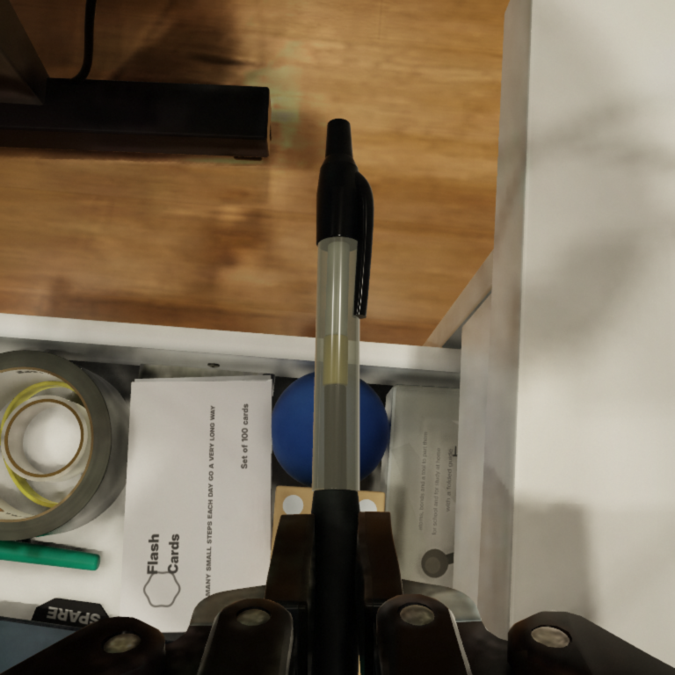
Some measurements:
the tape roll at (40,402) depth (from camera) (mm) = 407
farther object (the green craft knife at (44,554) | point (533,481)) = green craft knife at (44,554)
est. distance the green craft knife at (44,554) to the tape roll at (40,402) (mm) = 83
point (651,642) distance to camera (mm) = 172
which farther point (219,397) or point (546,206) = point (219,397)
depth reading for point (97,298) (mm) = 952
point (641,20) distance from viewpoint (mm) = 208
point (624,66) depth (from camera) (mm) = 205
